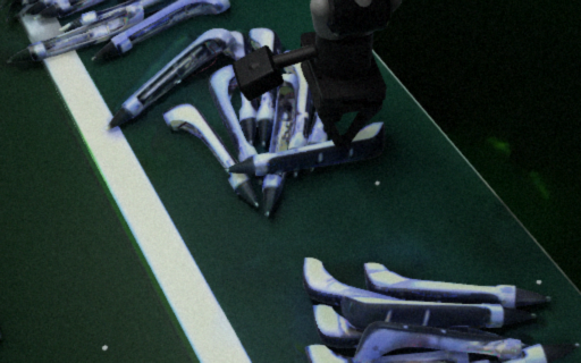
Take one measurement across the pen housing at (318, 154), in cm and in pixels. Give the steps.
Real size ≈ 14.9 cm
Opposite edges: (250, 173), (384, 137)
Size in pixels = √((384 - 250)² + (173 - 137)²) = 139 px
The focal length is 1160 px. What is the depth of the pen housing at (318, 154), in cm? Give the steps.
Distance from the camera = focal length · real size / size in pixels = 1160 · 14.9 / 139 = 124.3 cm
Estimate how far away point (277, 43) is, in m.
1.37
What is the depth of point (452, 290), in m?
1.10
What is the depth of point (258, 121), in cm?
130.1
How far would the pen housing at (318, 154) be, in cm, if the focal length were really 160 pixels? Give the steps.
Distance from the camera = focal length · real size / size in pixels = 160 · 14.9 / 139 = 17.2 cm
